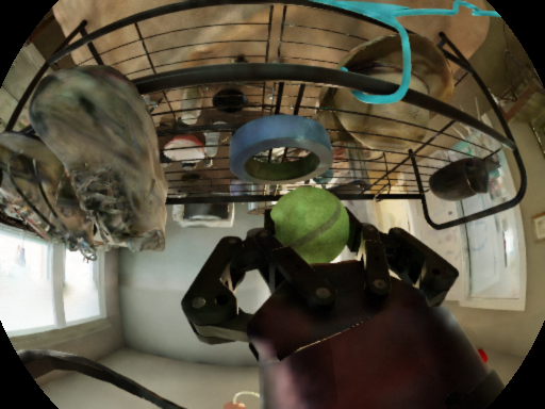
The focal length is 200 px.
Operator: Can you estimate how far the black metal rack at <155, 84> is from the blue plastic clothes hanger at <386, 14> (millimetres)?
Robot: About 207 mm
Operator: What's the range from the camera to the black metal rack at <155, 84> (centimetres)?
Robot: About 10.8 cm
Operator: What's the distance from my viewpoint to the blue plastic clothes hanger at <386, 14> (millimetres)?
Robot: About 107 mm
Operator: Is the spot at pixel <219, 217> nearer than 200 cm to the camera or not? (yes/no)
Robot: Yes
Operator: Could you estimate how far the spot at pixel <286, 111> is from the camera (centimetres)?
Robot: About 58.1 cm
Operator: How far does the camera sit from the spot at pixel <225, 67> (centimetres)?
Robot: About 11.0 cm
